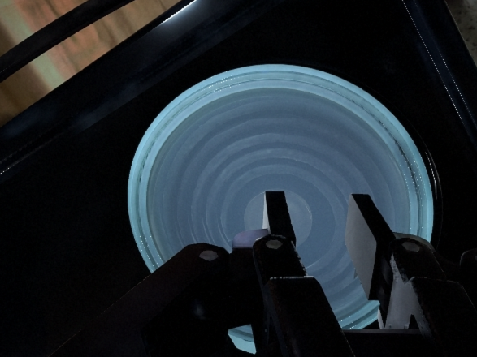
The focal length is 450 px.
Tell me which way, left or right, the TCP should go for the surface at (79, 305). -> left
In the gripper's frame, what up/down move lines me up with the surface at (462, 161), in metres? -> down 0.028 m
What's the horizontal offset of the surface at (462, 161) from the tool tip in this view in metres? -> right 0.126 m
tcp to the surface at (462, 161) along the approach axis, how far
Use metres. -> 0.134 m
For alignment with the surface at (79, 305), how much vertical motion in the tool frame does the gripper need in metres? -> down 0.184 m
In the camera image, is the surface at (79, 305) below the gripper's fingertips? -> yes
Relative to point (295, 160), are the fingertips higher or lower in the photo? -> lower
